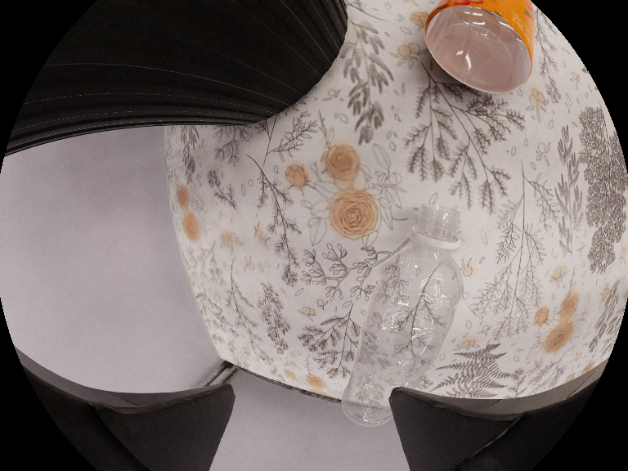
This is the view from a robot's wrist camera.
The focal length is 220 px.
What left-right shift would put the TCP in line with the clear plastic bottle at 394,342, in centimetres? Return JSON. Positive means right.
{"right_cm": 5.0}
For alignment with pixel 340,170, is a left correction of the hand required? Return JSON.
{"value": false}
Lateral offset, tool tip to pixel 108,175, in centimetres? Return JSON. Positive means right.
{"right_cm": -27.2}
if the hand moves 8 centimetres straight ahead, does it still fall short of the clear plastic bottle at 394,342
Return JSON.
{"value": false}
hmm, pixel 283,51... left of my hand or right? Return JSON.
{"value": "left"}
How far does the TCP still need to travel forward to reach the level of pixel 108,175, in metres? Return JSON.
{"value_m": 0.145}
